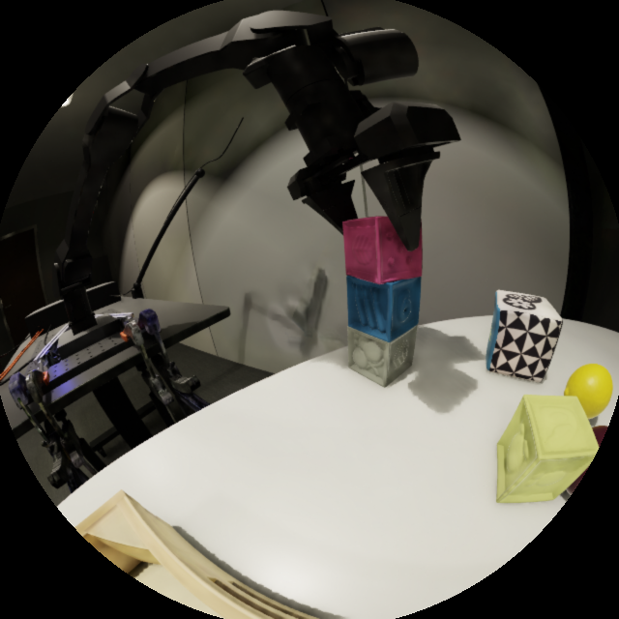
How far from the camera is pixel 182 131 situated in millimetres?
1114

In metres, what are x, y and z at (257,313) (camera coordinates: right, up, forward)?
(-0.317, -0.027, 1.333)

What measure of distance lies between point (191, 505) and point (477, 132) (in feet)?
3.984

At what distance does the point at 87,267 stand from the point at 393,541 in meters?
0.535

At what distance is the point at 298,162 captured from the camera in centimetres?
89.6

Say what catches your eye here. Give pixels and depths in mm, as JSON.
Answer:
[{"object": "gray cube", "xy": [381, 365], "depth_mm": 204}, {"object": "blue cube", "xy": [395, 301], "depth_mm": 182}, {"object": "yellow-green cube", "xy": [518, 442], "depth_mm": 75}]

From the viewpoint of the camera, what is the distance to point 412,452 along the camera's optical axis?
128 millimetres

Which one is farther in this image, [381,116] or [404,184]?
[404,184]

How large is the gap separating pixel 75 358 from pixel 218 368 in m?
1.447

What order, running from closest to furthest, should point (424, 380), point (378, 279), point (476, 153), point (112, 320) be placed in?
point (378, 279)
point (424, 380)
point (112, 320)
point (476, 153)

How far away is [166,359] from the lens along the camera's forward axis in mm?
283

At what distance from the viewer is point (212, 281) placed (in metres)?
1.434

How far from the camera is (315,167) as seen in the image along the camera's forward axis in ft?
0.663

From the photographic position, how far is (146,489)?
9.6 centimetres

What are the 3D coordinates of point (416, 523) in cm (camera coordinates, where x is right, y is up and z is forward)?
(6.3, -12.6, 7.5)

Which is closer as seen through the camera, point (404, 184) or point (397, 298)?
point (404, 184)

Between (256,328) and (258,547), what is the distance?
1345 millimetres

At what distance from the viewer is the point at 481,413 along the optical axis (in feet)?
0.464
